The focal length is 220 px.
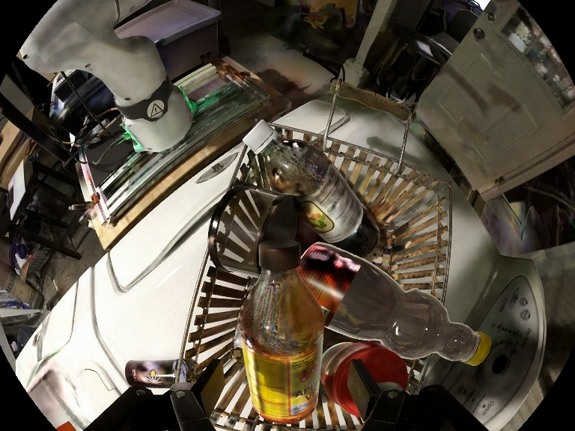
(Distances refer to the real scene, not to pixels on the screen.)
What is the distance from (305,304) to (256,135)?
5.93 inches

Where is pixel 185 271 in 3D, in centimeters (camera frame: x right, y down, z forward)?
(-13.9, 7.7, 26.6)

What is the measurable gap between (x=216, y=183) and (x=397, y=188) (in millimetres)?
272

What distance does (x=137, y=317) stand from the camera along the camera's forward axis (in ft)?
0.786

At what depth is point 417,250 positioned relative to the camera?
0.791 feet

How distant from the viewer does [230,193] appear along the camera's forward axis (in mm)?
185

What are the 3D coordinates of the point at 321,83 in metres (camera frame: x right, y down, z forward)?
(0.286, -1.108, 1.575)

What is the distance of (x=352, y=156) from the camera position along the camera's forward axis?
0.233m

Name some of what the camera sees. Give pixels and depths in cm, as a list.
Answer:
- basket (394, 108): 20.8 cm
- yellow capped bottle (363, 290): 18.2 cm
- dark translucent container (245, 225): 16.6 cm

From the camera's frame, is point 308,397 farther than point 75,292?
No

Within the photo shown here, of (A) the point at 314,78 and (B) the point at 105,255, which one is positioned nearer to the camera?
(B) the point at 105,255

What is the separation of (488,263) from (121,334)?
26.74 inches

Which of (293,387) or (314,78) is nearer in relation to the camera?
(293,387)

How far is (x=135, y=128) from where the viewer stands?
1.087 ft

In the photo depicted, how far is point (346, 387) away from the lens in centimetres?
12.8

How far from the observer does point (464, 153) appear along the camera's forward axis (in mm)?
1151

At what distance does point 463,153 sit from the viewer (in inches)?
45.55

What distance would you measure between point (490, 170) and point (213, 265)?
1.716 metres
